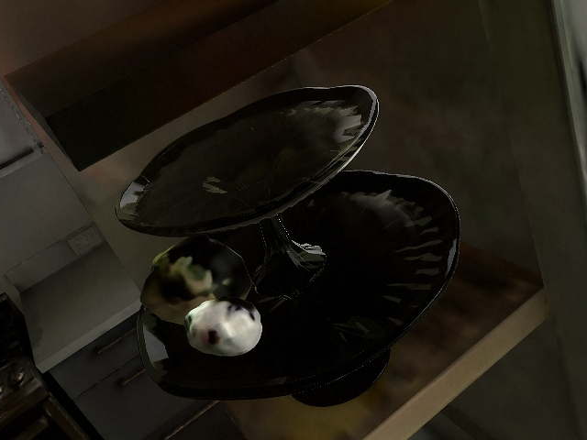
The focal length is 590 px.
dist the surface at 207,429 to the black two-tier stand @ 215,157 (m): 2.0
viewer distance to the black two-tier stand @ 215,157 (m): 0.5
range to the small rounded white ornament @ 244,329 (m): 0.4
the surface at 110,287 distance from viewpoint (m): 2.2
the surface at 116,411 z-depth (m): 2.1
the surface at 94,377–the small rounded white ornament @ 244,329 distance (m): 1.8
